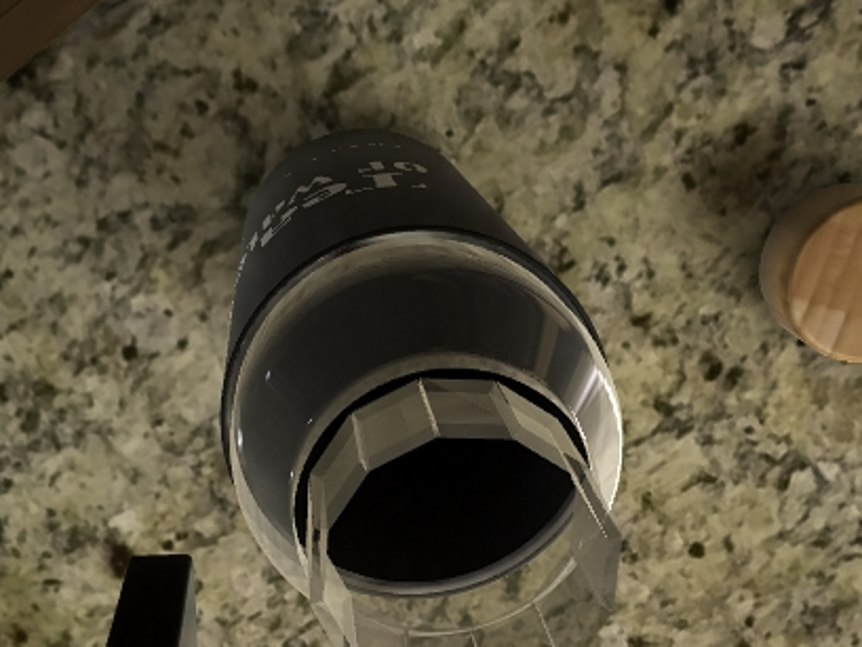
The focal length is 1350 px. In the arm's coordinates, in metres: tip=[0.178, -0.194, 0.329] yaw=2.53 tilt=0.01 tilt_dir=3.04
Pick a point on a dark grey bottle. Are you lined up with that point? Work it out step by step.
Dark grey bottle: pixel (422, 530)
Going straight down, the gripper lands at: (384, 243)
Offset right in the picture ≈ -0.001 m
Offset up in the picture ≈ -0.036 m
Picture right, in the arm's axes = (cos(yaw), sin(yaw)) = (cos(2.53), sin(2.53)) = (-0.819, 0.574)
Picture up, in the arm's axes = (-sin(yaw), cos(yaw)) = (-0.574, -0.819)
Move = offset right × picture right + offset up × picture up = -0.001 × (-0.819, 0.574) + (-0.036) × (-0.574, -0.819) = (0.021, 0.029) m
Target = tip + move = (0.178, -0.194) + (0.021, 0.029) = (0.199, -0.165) m
Distance to move = √(0.021² + 0.029²) = 0.036 m
Lined up (within 0.02 m)? 0.036 ≥ 0.02, so no
